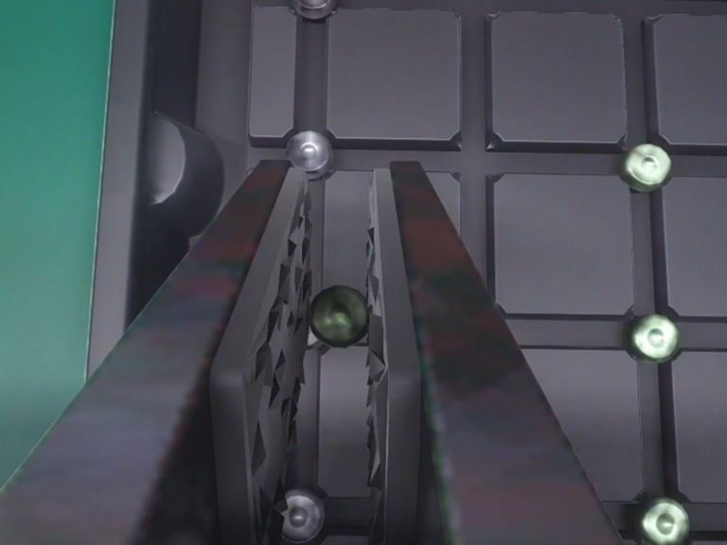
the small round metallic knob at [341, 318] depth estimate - 93 mm.
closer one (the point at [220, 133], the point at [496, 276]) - The point at [496, 276].
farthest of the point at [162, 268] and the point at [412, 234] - The point at [162, 268].
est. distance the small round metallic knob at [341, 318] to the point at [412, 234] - 32 mm.
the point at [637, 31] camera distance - 134 mm.
